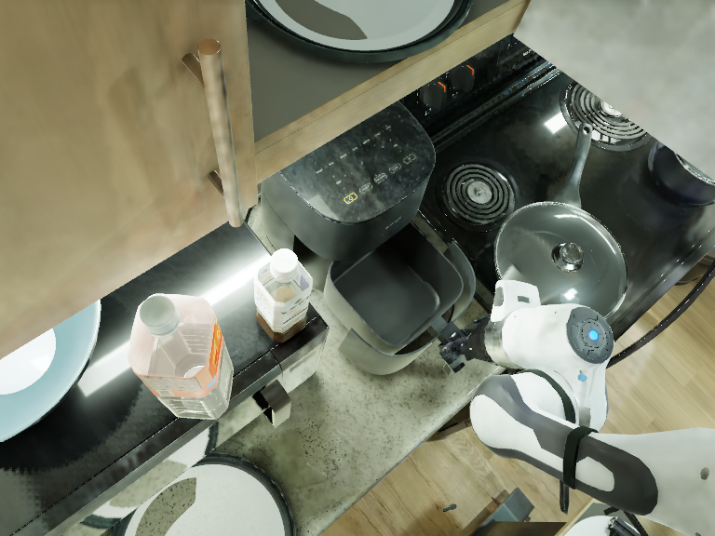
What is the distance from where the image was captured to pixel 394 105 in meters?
0.980

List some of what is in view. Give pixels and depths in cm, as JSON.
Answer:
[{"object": "large plastic bottle", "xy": [183, 363], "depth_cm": 53.0}, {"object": "dark cooking pot", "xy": [664, 160], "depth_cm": 124.5}, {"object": "fryer basket", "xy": [381, 320], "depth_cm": 112.0}]

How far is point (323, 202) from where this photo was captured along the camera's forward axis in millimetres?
891

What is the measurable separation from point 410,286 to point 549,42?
0.595 meters

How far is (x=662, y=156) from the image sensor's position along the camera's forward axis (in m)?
1.250

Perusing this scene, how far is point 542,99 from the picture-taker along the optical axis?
4.463 ft

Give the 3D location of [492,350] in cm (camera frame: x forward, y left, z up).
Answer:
(82.0, -19.6, -11.9)

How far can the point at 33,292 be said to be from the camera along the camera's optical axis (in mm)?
418

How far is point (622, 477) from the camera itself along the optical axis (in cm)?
54.8

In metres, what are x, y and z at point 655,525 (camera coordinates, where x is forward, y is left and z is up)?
(1.114, -0.586, -0.506)

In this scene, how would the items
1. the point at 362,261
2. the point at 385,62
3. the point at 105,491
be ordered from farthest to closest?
the point at 362,261, the point at 105,491, the point at 385,62

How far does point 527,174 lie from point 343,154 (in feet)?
1.731

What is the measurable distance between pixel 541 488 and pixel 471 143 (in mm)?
1239

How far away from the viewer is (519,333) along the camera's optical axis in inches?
29.95

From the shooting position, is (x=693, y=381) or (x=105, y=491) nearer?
(x=105, y=491)

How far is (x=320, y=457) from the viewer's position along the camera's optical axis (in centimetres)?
102.2

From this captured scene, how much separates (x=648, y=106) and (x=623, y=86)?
0.116ft

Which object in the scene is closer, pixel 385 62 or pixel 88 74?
pixel 88 74
